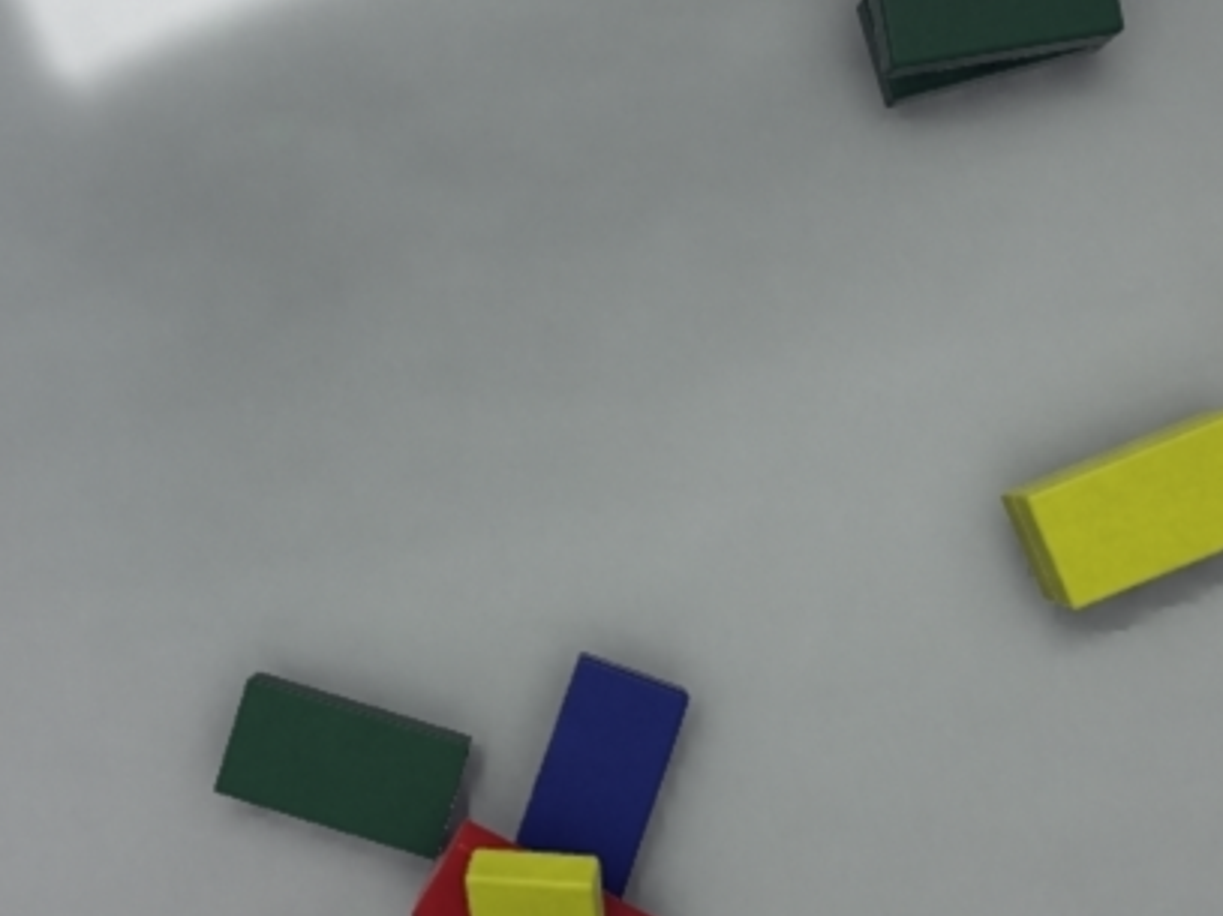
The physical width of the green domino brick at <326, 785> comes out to 22 mm.
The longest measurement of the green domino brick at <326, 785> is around 42 mm.
